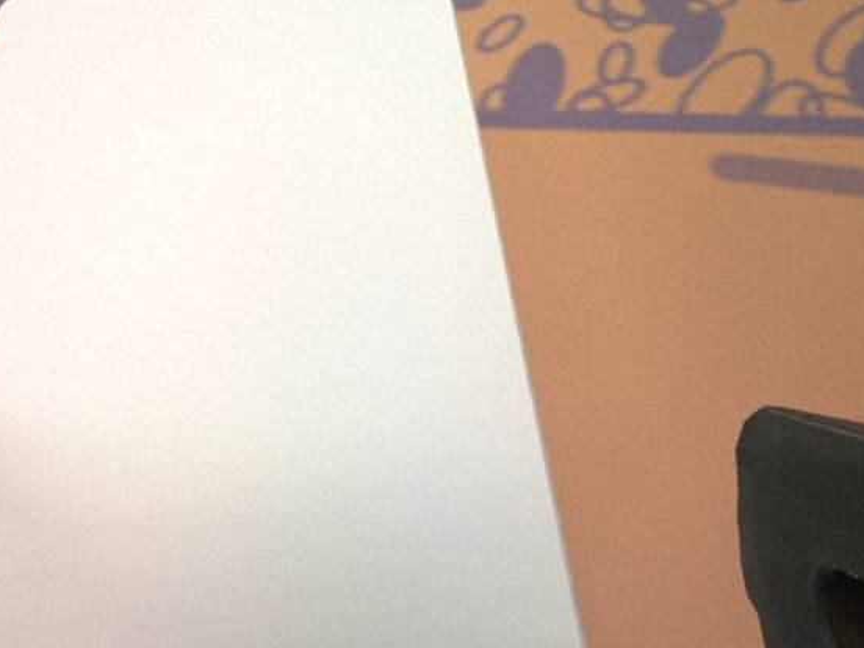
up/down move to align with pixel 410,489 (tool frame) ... down 0.014 m
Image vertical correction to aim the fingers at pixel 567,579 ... down
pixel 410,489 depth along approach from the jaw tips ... 0.021 m
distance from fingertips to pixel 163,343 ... 0.041 m
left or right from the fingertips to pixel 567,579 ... right
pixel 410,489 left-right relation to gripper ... right
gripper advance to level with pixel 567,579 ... 0.012 m
